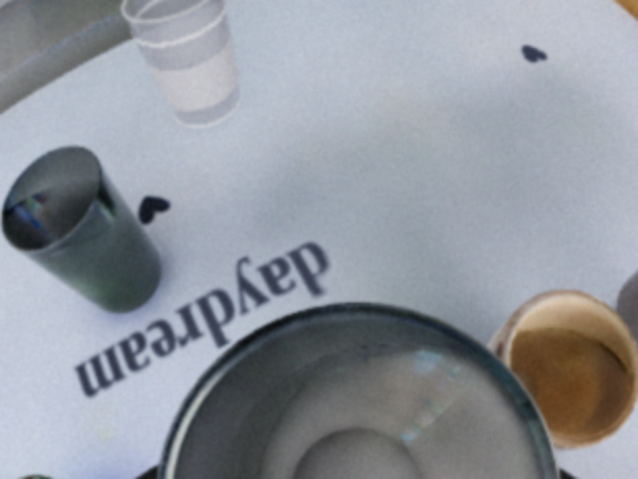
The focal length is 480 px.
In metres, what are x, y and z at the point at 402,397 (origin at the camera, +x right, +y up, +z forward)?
(0.024, -0.046, 0.132)

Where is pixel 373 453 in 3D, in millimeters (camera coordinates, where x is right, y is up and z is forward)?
(21, -82, 170)

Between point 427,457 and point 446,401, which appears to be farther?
point 427,457

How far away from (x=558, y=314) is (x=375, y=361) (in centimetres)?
12.9

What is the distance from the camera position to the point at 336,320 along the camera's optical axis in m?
0.099

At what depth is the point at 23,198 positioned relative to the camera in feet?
0.843

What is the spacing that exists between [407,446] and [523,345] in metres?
0.113

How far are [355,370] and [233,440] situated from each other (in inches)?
1.47

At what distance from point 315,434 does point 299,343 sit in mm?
79

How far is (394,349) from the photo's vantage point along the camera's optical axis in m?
0.108

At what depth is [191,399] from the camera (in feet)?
0.299

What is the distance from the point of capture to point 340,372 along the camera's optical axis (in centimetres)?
12.4

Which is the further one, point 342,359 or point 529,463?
point 342,359

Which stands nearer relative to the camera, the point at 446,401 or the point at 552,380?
the point at 446,401

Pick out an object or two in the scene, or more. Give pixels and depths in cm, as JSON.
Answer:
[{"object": "clear plastic cup", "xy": [160, 13], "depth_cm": 34.8}, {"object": "dark gray cup", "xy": [67, 181], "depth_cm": 27.9}]

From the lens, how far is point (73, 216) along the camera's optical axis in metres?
0.303

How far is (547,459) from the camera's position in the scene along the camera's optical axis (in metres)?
0.080

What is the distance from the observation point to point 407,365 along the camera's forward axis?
114 millimetres
